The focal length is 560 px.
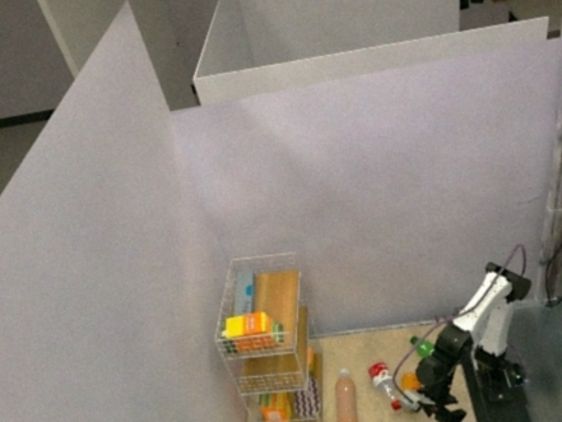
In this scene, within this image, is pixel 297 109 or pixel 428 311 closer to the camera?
pixel 297 109

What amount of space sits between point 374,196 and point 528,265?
0.61m

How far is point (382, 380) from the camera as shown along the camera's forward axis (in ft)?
5.61

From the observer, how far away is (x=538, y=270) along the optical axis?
181.4 centimetres

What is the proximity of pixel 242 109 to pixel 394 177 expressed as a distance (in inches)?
18.79

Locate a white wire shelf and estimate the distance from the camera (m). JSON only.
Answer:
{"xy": [281, 363], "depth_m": 1.609}

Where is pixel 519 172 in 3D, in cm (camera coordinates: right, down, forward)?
(68.6, -11.0, 160.0)

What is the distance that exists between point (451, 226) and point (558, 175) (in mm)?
334

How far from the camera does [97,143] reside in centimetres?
105.1

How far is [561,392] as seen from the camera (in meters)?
1.61

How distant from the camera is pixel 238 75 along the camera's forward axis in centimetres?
176.4

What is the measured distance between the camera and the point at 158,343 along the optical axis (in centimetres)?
117.3

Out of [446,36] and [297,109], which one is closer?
[297,109]

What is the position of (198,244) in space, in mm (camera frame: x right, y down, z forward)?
(-229, 92, 1556)

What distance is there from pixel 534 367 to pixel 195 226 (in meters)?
1.13

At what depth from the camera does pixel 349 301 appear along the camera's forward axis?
6.352 feet

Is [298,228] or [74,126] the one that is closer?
[74,126]

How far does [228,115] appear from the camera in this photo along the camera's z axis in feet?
4.92
